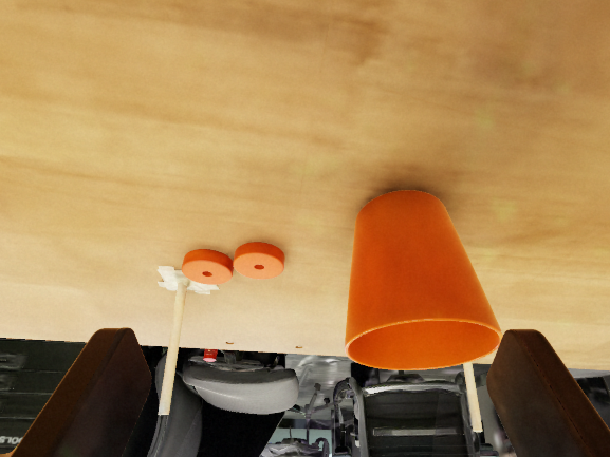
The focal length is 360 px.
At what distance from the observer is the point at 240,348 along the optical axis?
43.8 centimetres

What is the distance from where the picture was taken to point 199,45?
0.147 m

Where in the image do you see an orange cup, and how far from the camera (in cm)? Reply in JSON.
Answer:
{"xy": [401, 311], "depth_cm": 15.4}

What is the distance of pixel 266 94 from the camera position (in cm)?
16.3

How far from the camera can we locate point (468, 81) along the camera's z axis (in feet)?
0.508

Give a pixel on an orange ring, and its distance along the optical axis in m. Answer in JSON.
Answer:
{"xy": [214, 267], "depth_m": 0.264}

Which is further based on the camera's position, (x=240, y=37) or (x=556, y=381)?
(x=240, y=37)

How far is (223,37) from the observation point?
0.144 metres

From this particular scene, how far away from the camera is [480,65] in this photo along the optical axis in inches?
5.87

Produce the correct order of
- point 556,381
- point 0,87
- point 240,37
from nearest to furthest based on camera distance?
1. point 556,381
2. point 240,37
3. point 0,87

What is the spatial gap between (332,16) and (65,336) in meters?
0.440

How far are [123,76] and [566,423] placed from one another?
0.607ft

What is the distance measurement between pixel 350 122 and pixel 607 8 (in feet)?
0.339

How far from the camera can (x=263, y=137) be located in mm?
182

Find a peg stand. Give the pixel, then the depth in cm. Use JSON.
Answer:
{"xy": [167, 274], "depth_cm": 28.9}

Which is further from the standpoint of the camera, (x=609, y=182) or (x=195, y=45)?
(x=609, y=182)

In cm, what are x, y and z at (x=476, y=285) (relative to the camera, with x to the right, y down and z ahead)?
(8.1, 2.7, 16.9)

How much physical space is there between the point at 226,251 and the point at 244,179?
7.8 centimetres

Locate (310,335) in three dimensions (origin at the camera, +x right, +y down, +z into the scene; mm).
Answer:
(6, 118, 398)

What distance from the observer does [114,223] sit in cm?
24.2
